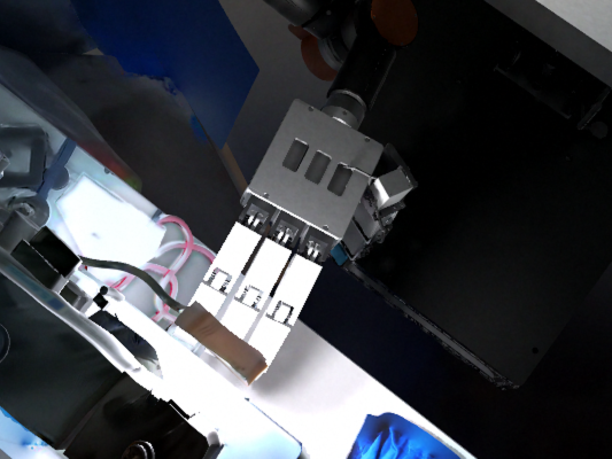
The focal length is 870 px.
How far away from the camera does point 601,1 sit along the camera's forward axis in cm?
62.3

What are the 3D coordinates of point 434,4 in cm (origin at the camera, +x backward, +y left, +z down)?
(-147.2, -21.6, -37.9)

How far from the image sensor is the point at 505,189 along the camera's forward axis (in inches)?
55.17

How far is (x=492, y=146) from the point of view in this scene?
4.650 ft

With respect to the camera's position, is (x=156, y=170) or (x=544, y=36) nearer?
(x=544, y=36)

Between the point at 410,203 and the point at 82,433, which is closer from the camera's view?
the point at 82,433

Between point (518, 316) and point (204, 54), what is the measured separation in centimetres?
65.2

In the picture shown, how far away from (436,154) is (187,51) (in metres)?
0.438

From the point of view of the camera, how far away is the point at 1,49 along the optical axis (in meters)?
1.323

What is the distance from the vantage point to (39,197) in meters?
1.009

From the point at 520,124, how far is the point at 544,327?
327 mm

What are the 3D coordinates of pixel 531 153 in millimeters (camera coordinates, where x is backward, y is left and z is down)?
(-1414, -363, -123)

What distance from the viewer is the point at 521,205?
4.577 ft

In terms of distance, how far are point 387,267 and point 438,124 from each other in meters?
0.252

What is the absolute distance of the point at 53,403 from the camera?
2.178 ft

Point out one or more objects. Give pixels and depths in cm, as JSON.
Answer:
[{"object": "white flat slab", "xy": [95, 218], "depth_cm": 100.8}, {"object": "blue-grey flat strip", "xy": [60, 180], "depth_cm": 101.9}, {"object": "looped cord", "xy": [183, 224], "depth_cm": 100.0}]

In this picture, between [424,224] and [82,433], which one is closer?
[82,433]

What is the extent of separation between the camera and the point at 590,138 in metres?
1.418
